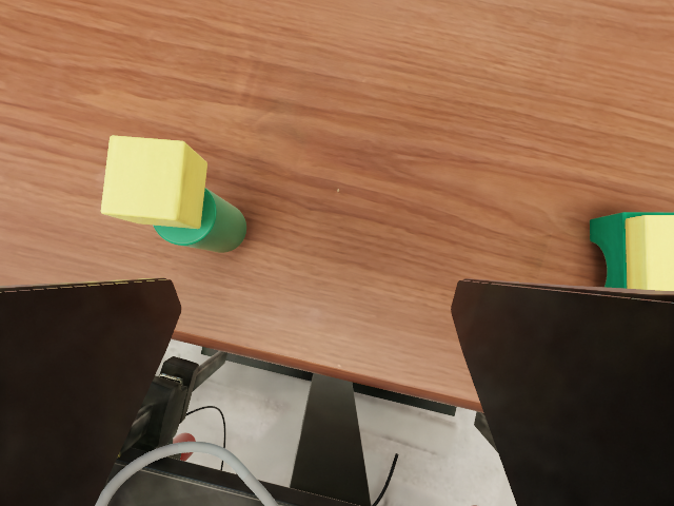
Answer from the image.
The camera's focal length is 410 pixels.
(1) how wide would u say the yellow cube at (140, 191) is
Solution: 0.038 m
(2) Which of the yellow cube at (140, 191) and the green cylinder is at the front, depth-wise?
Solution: the yellow cube
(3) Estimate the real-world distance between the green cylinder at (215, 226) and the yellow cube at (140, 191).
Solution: 0.038 m
